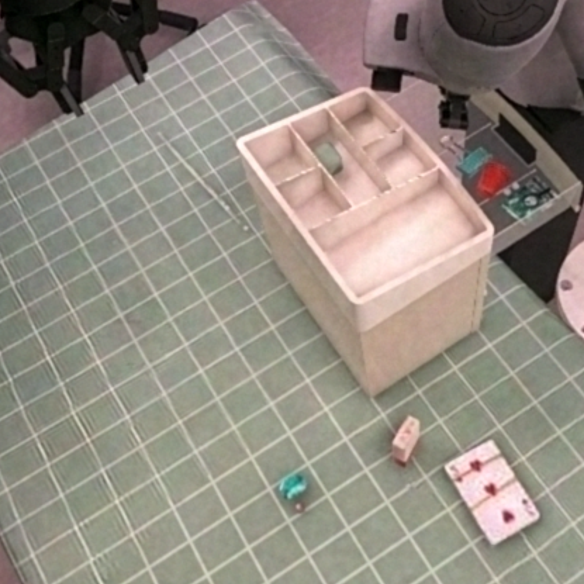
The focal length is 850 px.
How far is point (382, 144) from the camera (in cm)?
83.9
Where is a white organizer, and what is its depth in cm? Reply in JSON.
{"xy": [400, 252], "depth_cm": 79.9}
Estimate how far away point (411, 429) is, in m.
0.837
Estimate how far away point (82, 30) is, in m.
0.604
